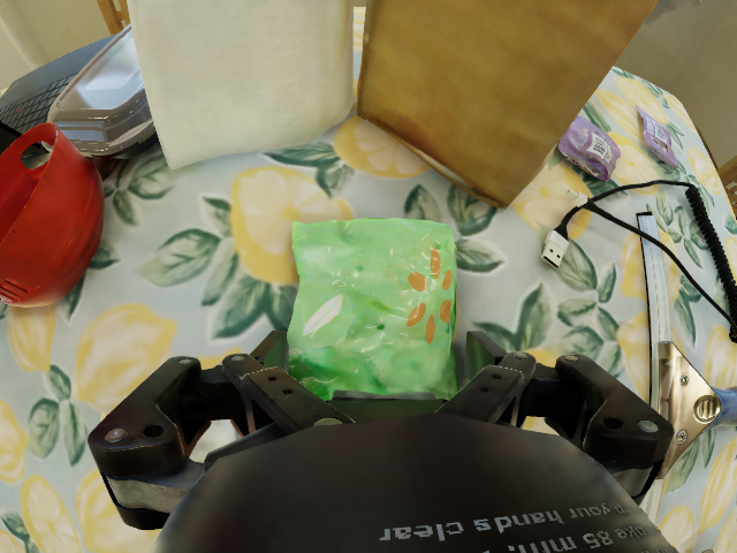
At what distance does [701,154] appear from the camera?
0.25m

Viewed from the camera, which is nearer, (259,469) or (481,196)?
(259,469)

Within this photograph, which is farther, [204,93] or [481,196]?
[481,196]

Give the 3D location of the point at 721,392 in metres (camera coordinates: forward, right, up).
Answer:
(0.126, 0.241, -0.079)

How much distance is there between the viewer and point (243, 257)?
17.6 cm

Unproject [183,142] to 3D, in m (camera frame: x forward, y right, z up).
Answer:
(0.161, -0.106, 0.077)

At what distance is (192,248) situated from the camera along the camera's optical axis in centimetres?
18.0

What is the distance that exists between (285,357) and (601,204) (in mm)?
239

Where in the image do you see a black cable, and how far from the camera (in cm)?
(556, 251), 18.1 cm

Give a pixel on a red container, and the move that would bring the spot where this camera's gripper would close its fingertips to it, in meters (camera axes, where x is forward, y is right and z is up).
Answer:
(32, 245), offset (-0.045, -0.195, 0.051)

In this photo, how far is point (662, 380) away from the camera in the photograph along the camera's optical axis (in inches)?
5.90

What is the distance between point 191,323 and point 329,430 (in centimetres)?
16.4

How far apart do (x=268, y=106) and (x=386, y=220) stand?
3.51 inches

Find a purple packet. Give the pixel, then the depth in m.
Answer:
[584,150], 0.209 m

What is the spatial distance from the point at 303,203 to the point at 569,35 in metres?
0.15

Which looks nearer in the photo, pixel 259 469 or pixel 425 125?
pixel 259 469

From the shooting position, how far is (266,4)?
103mm

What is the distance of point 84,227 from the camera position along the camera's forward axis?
0.513 ft

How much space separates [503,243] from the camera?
19.0cm

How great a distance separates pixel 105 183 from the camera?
0.18 m
